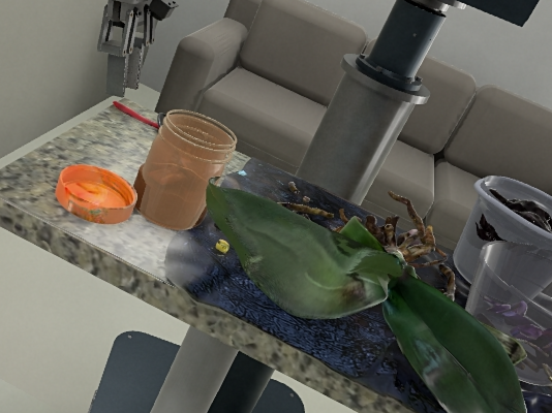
- What's the length of the vector from the surface at x=182, y=267 to the surface at x=159, y=368?
- 46.0 inches.
- What's the length of the vector from the green orchid plant near x=448, y=358 to the surface at x=411, y=300?
- 3.0 inches.
- What's the length of the vector from the surface at x=154, y=2 to the surface at x=257, y=311?
- 15.8 inches.
- What's the length of the vector from the surface at x=484, y=227 to the surface at x=231, y=177?
- 11.8 inches.
- The green orchid plant near x=448, y=358 further away than the surface at x=231, y=177? True or false?
- False.
